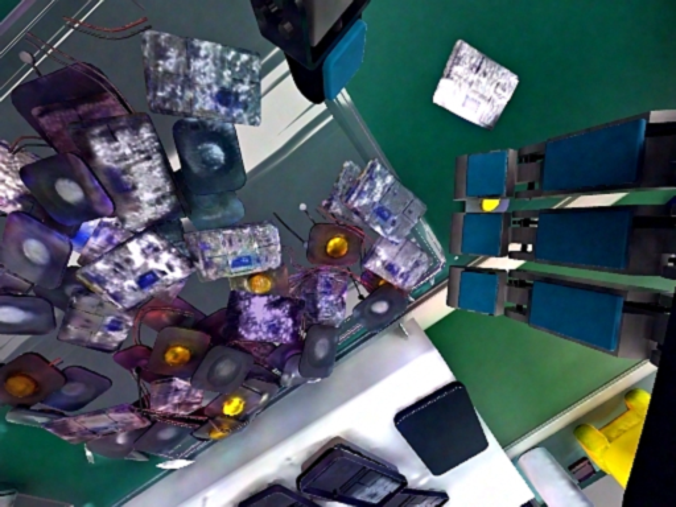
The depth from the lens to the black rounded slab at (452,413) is 27.5cm.
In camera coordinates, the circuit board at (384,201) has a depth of 20.4cm.
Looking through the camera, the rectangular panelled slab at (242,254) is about 19.8cm away.
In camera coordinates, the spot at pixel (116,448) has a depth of 24.2cm.
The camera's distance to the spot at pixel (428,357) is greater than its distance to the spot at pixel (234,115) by 7.7cm.
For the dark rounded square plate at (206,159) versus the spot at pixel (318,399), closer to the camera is the dark rounded square plate at (206,159).
